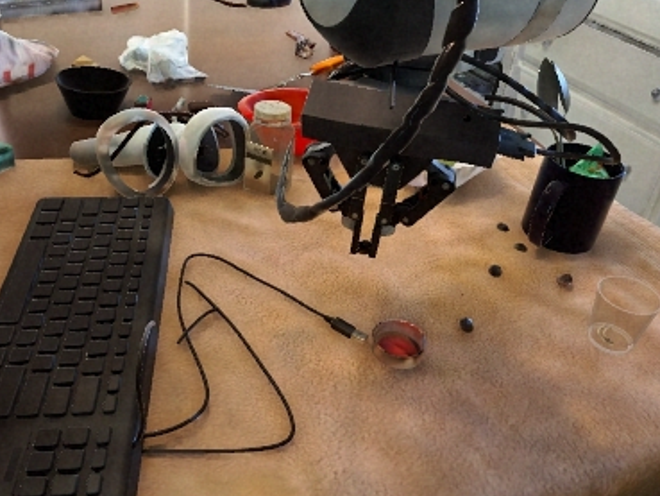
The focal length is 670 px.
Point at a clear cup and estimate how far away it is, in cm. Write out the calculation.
Position in the image: (616, 333)
Edges: (616, 354), (633, 279)
Apparent size = √((633 - 616)² + (354 - 279)²) = 77 px
Physical size ≈ 6.8 cm
Depth = focal length × physical size / apparent size = 670 × 6.8 / 77 = 59.2 cm
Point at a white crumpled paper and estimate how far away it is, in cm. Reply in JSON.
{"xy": [142, 59], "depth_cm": 102.4}
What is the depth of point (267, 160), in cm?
73.9
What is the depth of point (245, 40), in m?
1.199
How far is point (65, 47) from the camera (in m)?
1.084
